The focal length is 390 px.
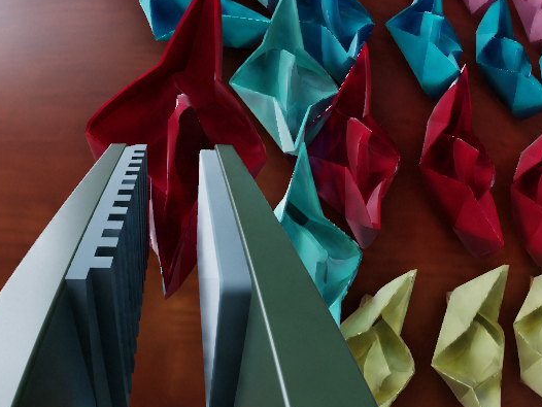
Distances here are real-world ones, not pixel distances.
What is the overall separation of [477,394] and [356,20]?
7.18 inches

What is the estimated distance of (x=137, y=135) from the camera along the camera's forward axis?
0.306 feet

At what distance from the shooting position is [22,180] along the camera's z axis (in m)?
0.137

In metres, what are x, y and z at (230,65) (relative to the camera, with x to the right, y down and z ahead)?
(-0.016, -0.062, 0.167)

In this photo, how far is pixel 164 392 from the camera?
0.443 feet

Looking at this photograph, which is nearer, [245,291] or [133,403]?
[245,291]

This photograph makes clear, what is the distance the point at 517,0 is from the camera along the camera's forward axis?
0.698 feet

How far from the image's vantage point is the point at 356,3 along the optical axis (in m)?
0.170

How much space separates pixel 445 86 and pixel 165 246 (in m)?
0.147

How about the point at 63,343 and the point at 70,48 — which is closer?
the point at 63,343

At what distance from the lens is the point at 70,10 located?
0.512 ft

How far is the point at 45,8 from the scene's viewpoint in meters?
0.154

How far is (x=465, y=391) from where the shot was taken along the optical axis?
145mm

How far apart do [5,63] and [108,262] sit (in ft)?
0.550

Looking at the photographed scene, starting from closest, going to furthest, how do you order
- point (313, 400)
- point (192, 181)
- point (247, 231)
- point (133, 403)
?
point (313, 400), point (247, 231), point (192, 181), point (133, 403)

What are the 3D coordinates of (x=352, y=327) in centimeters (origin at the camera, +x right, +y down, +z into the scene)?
(3.2, 4.5, 13.9)

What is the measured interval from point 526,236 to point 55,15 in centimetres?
26.2
